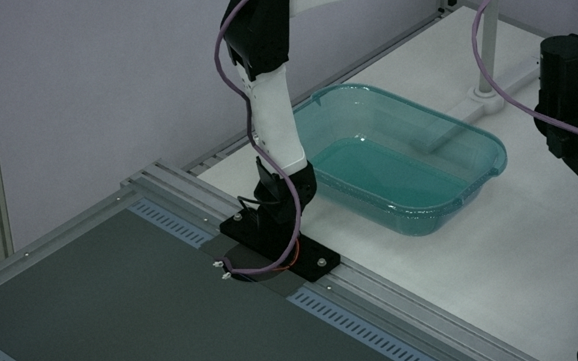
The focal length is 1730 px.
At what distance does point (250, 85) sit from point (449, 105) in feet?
1.996

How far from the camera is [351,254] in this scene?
2629 mm

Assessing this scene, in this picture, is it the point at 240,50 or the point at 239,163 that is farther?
the point at 239,163

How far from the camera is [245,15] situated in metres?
2.414

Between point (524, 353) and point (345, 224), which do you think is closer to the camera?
point (524, 353)

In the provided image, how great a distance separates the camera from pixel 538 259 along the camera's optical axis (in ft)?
8.541

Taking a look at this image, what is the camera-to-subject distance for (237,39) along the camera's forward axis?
94.50 inches

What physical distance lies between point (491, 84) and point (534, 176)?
66.1cm

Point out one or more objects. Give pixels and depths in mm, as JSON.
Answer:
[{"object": "teal clear plastic basin", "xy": [386, 159], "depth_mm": 2822}]

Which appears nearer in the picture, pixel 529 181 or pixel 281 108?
pixel 281 108

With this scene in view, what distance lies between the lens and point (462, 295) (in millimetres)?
2541

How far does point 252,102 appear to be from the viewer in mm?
2472

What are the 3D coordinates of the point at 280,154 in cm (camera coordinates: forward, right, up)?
(252.1, -1.2, 3.8)

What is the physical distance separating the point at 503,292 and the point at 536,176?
11.84 inches

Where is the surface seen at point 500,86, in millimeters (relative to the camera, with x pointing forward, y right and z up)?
(2957, 361, 161)

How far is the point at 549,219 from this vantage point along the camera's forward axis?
2.684 m

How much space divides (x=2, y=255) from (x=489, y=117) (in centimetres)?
84.4

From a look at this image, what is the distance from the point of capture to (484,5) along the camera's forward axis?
218.8 cm
